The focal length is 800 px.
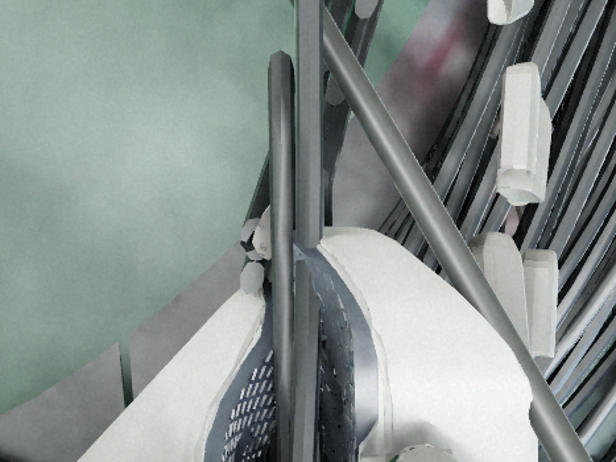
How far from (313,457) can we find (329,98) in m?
0.050

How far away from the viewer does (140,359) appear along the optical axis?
175mm

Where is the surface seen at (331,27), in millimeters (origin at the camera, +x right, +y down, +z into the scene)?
(3, -27, 104)

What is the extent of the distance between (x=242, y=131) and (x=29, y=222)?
0.049m

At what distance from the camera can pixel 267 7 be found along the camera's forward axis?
17.3 cm

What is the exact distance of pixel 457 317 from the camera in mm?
88

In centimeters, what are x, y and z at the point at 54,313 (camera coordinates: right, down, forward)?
(-5.4, 1.8, 17.5)

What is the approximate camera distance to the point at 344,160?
0.174 m

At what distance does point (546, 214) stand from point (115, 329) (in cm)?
9.4

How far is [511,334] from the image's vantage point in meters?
0.089

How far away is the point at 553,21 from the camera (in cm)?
14.5

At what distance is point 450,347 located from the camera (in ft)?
0.283

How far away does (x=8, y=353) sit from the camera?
175 millimetres

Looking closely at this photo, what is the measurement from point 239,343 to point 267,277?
0.58 inches

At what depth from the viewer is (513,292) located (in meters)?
0.101

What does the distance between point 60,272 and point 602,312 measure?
0.116 meters

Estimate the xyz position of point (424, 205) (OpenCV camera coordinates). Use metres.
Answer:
(0.014, -0.003, 0.095)

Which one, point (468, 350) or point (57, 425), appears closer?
point (468, 350)

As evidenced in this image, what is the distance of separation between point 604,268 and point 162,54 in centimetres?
10.5

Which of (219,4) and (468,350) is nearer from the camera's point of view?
(468,350)
